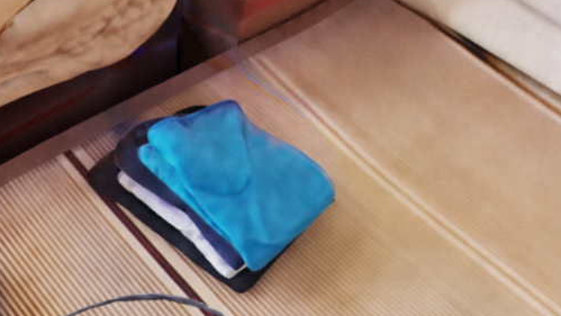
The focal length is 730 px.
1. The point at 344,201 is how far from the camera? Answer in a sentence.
The distance between the lens and the point at 344,201 is 117.2 cm.
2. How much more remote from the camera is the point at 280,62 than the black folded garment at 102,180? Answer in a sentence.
The range offset of the point at 280,62 beyond the black folded garment at 102,180 is 24.4 cm.
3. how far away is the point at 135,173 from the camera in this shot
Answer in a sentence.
The camera sees the point at 135,173 at a depth of 105.1 cm.
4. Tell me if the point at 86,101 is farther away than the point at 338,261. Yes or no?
yes
